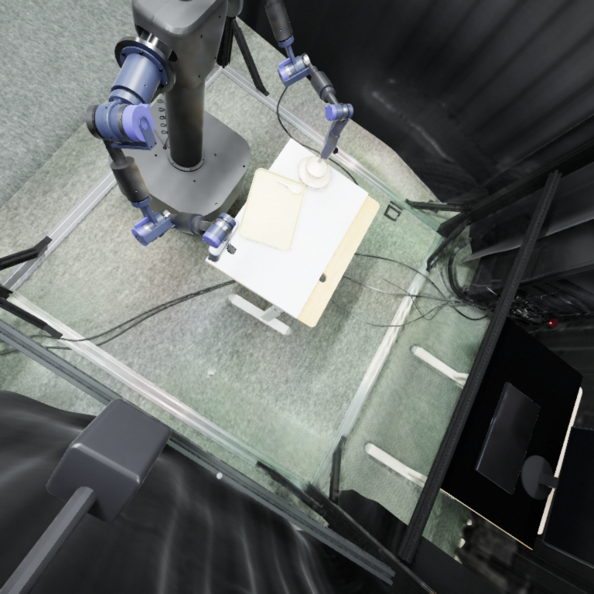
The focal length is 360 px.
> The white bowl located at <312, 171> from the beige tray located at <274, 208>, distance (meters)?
0.29
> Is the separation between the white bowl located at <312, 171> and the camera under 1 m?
nope
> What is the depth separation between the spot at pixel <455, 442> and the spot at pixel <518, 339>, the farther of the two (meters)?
0.45
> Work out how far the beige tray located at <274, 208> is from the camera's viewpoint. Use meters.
1.76
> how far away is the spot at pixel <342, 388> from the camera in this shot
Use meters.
2.32
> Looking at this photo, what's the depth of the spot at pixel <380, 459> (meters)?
2.27
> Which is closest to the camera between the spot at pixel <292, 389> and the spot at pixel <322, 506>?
spot at pixel <322, 506>
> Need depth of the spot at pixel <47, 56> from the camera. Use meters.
2.19
